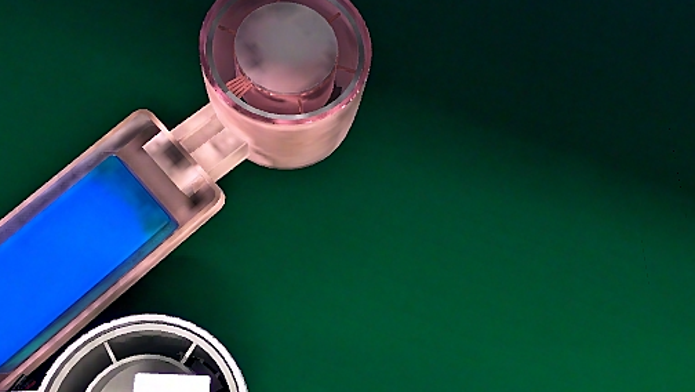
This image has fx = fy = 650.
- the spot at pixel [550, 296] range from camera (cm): 27.2
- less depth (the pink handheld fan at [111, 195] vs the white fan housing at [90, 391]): white fan housing
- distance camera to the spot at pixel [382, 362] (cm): 25.6
